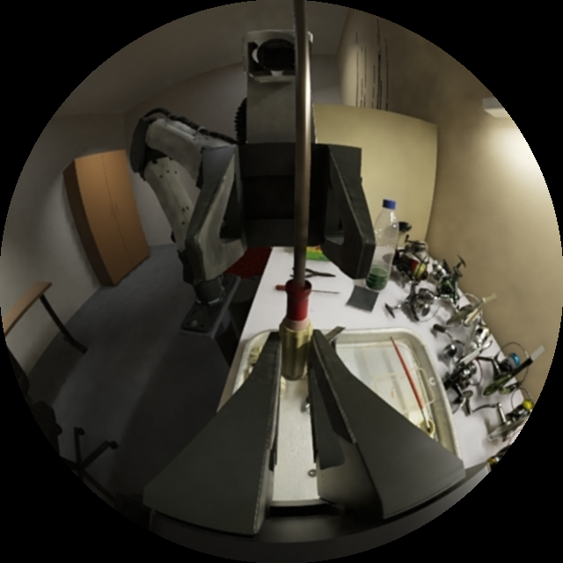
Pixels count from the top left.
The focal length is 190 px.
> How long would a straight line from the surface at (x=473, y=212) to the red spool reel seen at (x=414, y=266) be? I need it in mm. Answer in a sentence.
The vector from the surface at (x=473, y=212) to the red spool reel seen at (x=414, y=266) has a length of 260 mm.
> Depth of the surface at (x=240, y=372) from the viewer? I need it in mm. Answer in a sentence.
In this image, the depth of the surface at (x=240, y=372) is roughly 265 mm.
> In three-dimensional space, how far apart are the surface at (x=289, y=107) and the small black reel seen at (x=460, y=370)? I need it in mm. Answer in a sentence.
The surface at (x=289, y=107) and the small black reel seen at (x=460, y=370) are 370 mm apart.
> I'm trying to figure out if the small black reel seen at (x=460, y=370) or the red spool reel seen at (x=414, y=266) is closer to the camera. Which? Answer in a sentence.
Of the red spool reel seen at (x=414, y=266) and the small black reel seen at (x=460, y=370), the one nearer the lens is the small black reel.
